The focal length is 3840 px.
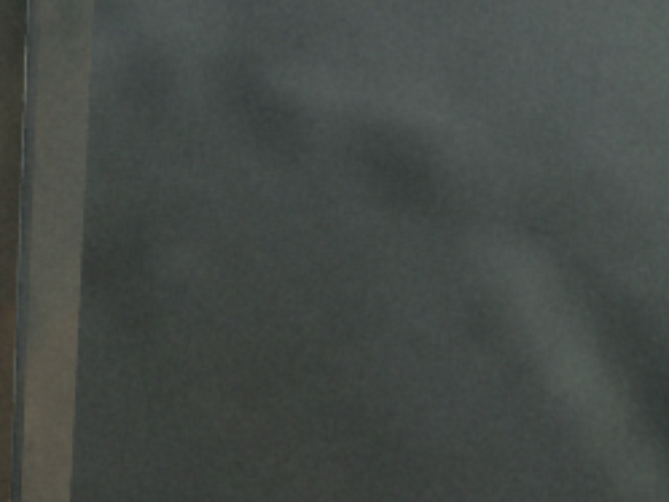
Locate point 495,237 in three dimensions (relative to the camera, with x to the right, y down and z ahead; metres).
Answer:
(0.036, -0.003, 0.860)

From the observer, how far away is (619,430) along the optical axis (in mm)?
879

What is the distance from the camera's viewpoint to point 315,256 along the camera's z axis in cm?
87.7

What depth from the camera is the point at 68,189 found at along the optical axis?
0.869m

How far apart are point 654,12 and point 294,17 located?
0.267 feet

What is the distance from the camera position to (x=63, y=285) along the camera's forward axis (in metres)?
0.883

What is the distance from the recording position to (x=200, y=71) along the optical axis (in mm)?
858

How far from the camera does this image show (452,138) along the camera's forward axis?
849 mm

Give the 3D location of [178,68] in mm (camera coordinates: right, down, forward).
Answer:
(-35, -41, 859)

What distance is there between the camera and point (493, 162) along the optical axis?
0.849 m

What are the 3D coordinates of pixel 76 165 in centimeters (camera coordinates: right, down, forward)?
(-5.8, -1.9, 87.1)

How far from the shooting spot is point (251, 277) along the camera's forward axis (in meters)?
0.885

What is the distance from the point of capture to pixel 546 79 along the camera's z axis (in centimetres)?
83.3
